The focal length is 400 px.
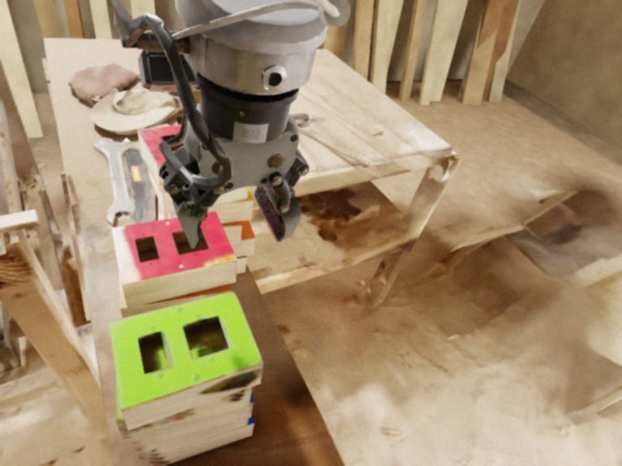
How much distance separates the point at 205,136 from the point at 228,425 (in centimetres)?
35.4

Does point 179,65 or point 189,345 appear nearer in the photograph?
point 179,65

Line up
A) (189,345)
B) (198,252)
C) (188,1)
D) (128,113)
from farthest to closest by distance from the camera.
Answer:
1. (128,113)
2. (198,252)
3. (189,345)
4. (188,1)

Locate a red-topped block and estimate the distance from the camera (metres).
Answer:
[171,256], 0.404 metres

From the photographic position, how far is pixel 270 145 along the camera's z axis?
268mm

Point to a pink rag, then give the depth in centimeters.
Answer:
(110, 79), 98.7 centimeters

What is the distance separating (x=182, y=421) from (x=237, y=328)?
0.323 feet

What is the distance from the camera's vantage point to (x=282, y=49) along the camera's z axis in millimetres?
196

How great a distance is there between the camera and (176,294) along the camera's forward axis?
41.3cm

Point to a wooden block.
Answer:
(245, 430)

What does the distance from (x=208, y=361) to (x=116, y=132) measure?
71.3cm

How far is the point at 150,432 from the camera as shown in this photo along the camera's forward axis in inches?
14.16

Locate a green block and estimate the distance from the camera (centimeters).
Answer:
(202, 349), 37.3 centimeters

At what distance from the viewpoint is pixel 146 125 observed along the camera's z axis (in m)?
0.88

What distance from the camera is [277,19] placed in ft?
0.66

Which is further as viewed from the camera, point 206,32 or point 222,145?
point 222,145

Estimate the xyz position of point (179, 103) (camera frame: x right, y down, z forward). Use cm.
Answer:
(-32.0, -31.4, 96.9)

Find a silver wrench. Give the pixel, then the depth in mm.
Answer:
(101, 144), 822 mm

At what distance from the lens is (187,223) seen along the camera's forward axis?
30.2cm

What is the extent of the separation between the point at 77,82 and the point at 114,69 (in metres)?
0.11

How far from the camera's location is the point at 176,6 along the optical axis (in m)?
0.20

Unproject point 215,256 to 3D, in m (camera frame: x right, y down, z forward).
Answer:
(-0.099, 0.024, 0.415)
